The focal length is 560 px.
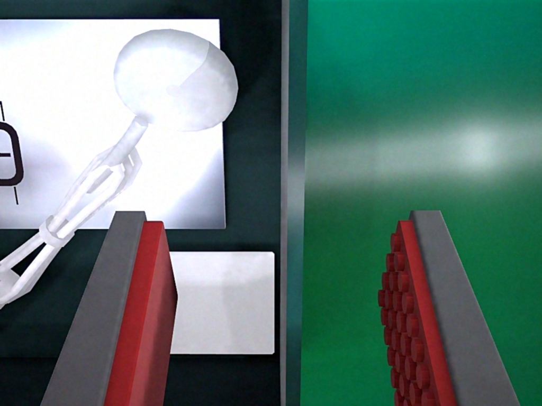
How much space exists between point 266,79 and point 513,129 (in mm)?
65

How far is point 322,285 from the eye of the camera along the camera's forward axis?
0.529ft

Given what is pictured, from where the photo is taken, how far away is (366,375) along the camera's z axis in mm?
172

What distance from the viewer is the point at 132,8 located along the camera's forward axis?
0.134m

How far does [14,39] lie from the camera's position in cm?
13.4

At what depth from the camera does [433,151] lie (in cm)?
14.8

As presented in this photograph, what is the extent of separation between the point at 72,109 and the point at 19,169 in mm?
22

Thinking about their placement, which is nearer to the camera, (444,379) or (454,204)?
(444,379)

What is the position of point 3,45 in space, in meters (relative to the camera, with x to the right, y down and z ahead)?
(-0.064, -0.038, 0.135)

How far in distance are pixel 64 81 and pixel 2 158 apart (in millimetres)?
27

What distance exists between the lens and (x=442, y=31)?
138 mm

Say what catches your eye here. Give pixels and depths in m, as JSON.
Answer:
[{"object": "white watch charger", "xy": [182, 93], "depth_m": 0.126}]

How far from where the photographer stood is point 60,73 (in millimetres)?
137

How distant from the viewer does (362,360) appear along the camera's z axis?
0.170 m

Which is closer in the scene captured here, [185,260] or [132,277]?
[132,277]

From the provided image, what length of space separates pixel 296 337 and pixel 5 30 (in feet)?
0.342

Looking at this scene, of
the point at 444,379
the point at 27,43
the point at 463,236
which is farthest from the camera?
the point at 463,236

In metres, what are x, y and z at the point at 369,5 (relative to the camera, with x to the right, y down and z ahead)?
(0.024, -0.048, 0.136)
